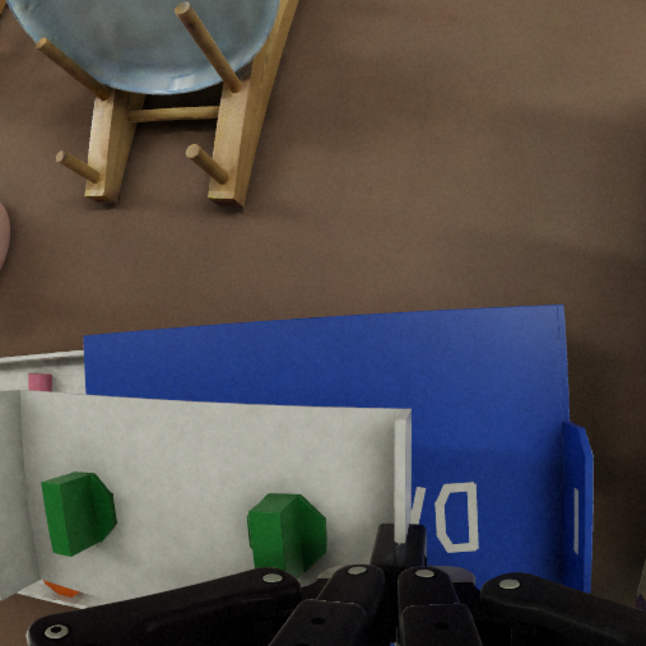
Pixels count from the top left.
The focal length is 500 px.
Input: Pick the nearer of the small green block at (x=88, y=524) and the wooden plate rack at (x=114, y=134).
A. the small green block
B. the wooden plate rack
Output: A
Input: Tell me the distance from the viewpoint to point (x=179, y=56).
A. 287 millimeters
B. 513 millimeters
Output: A
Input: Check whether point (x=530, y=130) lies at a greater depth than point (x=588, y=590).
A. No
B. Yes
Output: B
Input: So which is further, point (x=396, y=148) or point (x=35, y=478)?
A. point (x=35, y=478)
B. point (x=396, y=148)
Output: B
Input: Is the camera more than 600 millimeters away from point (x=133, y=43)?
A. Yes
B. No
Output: B
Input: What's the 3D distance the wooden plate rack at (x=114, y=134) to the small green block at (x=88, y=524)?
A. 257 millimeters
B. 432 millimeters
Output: A
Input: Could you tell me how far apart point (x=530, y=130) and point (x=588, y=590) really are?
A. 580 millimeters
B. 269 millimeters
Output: B
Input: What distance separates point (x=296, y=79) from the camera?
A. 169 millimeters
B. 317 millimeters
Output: B
